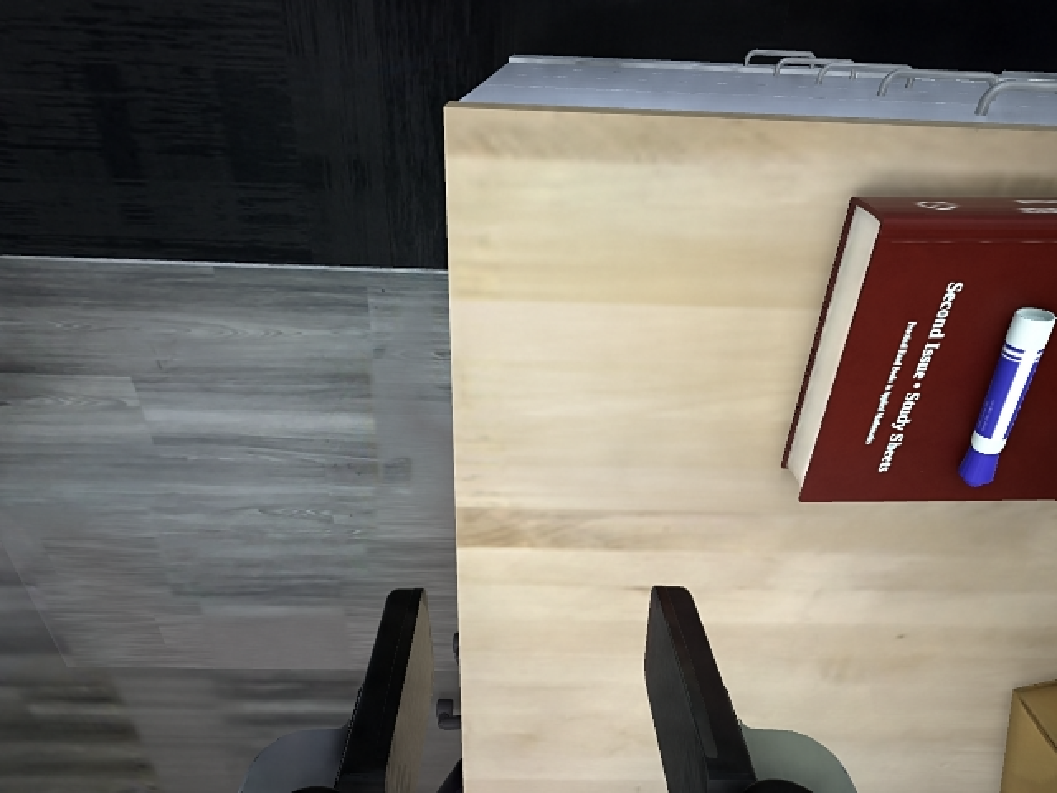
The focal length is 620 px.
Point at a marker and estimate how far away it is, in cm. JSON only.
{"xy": [1003, 398], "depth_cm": 36.7}
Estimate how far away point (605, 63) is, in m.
0.871
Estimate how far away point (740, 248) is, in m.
0.374
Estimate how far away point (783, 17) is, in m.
1.063
